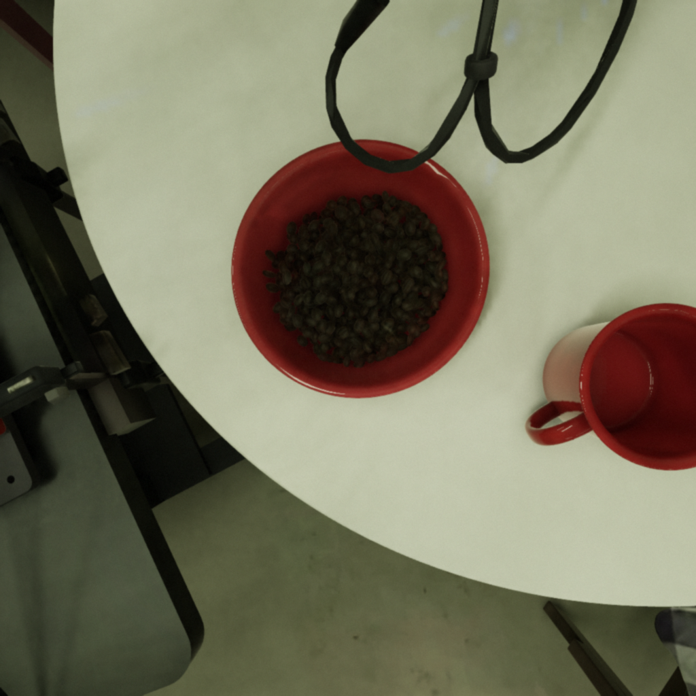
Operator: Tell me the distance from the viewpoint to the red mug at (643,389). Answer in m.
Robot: 0.314m
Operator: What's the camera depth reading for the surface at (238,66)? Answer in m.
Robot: 0.354m
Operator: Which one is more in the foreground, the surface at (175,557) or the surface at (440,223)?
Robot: the surface at (440,223)
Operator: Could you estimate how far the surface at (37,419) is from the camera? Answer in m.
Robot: 0.330m
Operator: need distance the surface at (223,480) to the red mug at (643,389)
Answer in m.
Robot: 1.007m
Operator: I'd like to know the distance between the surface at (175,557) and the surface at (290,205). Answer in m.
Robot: 1.114m
